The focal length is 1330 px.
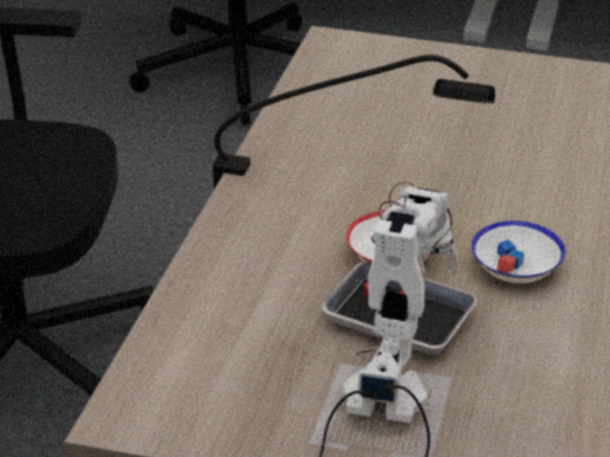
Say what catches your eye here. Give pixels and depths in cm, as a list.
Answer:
- white dish (528, 237): 201.4 cm

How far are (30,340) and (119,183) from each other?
0.794 meters

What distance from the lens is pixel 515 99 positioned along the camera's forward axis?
239.8 centimetres

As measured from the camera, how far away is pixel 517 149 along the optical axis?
7.408ft

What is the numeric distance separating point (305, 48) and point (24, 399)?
968mm

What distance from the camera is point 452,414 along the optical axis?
5.654 ft

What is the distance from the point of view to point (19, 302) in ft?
9.245

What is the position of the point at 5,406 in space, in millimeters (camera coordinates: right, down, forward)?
(-629, 375, 2839)

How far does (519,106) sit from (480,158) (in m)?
0.198

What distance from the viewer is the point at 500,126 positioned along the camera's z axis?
7.616 feet

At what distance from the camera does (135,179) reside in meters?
3.548

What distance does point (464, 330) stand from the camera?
1863 mm

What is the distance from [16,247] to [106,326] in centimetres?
60.1

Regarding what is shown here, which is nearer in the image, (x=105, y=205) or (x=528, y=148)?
(x=528, y=148)

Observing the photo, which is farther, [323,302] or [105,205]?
[105,205]

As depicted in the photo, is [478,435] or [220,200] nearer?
[478,435]

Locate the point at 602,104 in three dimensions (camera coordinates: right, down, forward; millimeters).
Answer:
(540, -227, 2383)

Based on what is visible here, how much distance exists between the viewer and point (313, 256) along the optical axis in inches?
79.25
